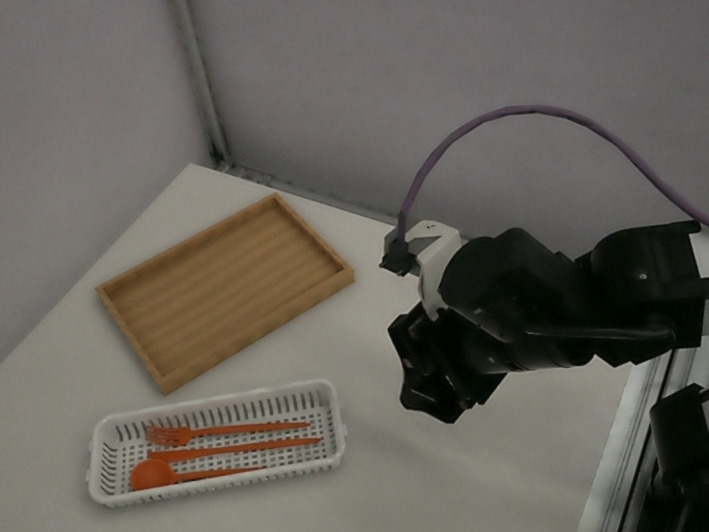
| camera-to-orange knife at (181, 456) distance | 842 millimeters |
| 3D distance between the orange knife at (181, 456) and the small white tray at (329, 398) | 176 millimeters |
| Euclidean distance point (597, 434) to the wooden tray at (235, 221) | 550 millimeters |
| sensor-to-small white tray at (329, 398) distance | 864 millimeters |
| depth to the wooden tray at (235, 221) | 1064 millimeters |
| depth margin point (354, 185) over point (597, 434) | 332 millimeters |
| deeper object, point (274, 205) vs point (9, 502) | point (274, 205) |
